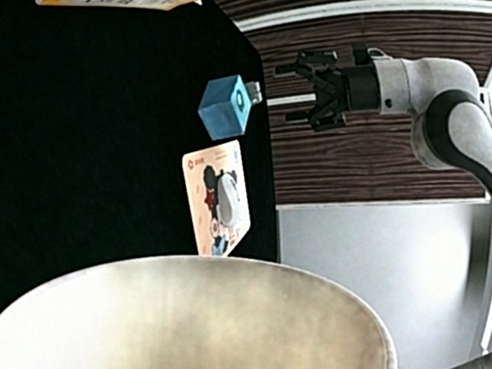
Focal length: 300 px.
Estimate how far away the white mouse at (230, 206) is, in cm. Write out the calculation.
True size ≈ 10.1 cm
Edges: (228, 173), (232, 227)
Apparent size = √((232 - 228)² + (227 - 173)²) = 54 px
Distance = focal length · true size / apparent size = 300 · 10.1 / 54 = 56.1 cm
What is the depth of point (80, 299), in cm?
7.2
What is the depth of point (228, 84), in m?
0.49
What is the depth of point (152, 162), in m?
0.38
